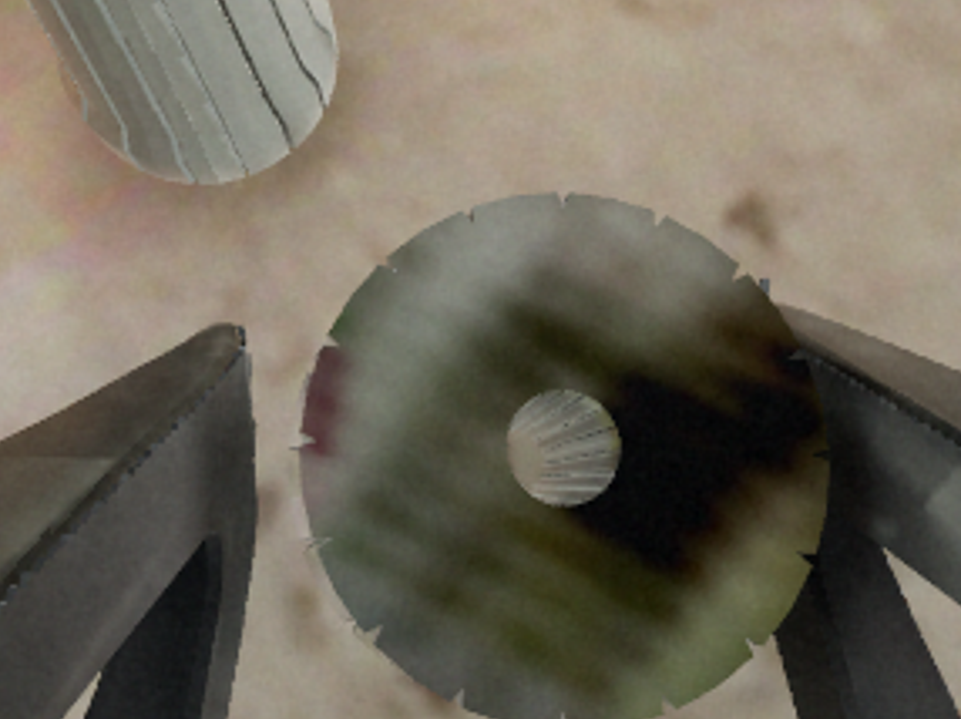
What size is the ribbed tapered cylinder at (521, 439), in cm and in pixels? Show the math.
True size ≈ 3.2 cm
Edge pixels: (326, 342), (802, 580)
Size in the image = sqrt((802 - 326)^2 + (580 - 342)^2) = 532 px
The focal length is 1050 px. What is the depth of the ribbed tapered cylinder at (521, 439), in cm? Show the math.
Distance = focal length * true size / size in the image = 1050 * 3.2 / 532 = 6.3 cm
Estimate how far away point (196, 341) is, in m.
0.08
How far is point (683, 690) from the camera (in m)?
0.06
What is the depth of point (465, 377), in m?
0.07
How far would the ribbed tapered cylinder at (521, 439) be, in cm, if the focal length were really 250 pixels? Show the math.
Distance = focal length * true size / size in the image = 250 * 3.2 / 532 = 1.5 cm
